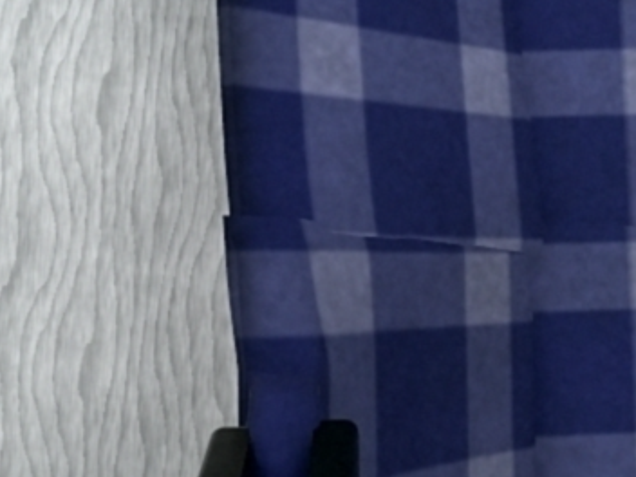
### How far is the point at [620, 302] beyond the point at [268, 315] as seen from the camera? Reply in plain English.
Measured from the camera, the point at [620, 302] sits behind the point at [268, 315] by 2.2 in.

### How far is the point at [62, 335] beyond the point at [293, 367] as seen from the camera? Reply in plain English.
Measured from the camera, the point at [62, 335] sits behind the point at [293, 367] by 3.7 in.

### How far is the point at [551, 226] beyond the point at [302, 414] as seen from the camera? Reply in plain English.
Measured from the camera, the point at [551, 226] sits behind the point at [302, 414] by 2.9 in.

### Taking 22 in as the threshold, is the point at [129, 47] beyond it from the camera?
no

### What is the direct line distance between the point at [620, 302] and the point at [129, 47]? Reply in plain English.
The vector from the point at [620, 302] to the point at [129, 47] has a length of 5.1 in.

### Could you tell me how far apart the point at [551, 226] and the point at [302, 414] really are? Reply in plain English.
Going straight from the point at [551, 226] to the point at [302, 414] covers 3.7 in.

